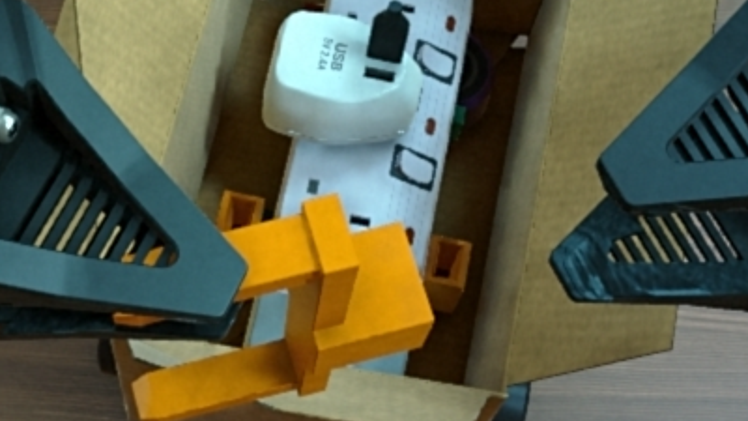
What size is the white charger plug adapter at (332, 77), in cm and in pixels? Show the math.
Real size ≈ 6.4 cm
Edges: (265, 86), (418, 67)
Size in pixels = √((418 − 265)² + (86 − 67)²) = 154 px
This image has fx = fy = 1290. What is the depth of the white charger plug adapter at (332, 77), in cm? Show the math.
Depth = focal length × real size / size in pixels = 1290 × 6.4 / 154 = 53.6 cm
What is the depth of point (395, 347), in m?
0.336
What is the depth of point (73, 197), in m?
0.286
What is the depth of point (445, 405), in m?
0.434
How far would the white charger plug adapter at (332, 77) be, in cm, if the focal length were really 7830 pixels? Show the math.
Depth = focal length × real size / size in pixels = 7830 × 6.4 / 154 = 325.4 cm
